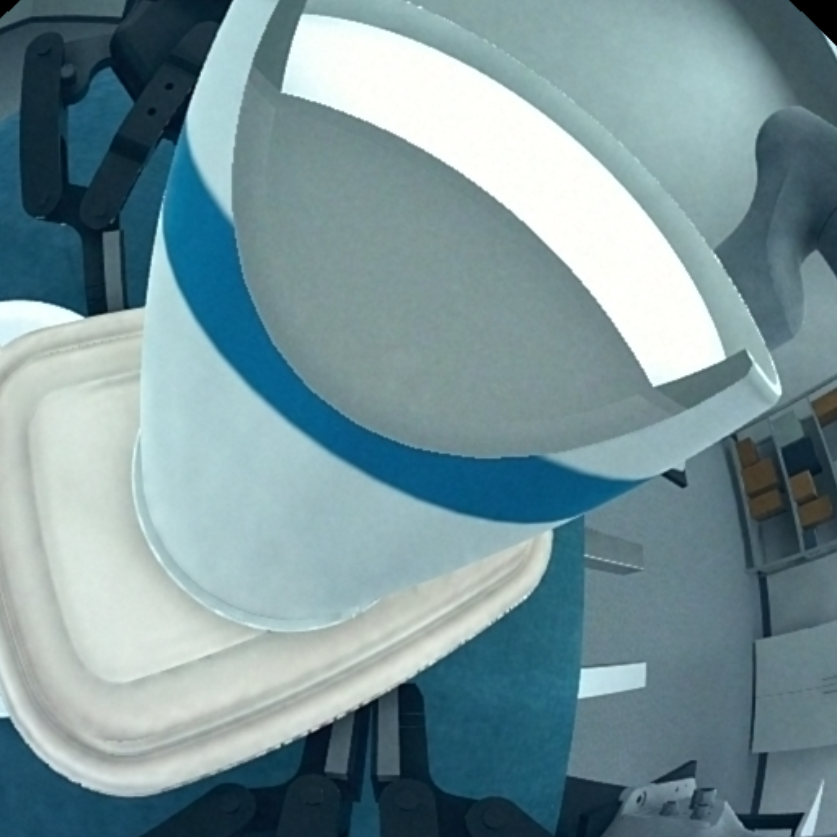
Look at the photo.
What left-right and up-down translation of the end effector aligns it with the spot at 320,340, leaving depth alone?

1.1 centimetres left and 9.5 centimetres up.

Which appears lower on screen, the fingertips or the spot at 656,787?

The spot at 656,787.

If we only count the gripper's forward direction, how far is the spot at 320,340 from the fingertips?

Approx. 3.1 centimetres.

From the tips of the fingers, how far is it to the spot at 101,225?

Approx. 15.6 centimetres.

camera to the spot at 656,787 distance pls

Approx. 21.3 centimetres.

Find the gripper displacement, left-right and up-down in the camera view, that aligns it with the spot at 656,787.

23.1 centimetres right and 25.2 centimetres down.

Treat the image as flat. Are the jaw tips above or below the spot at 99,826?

Above.

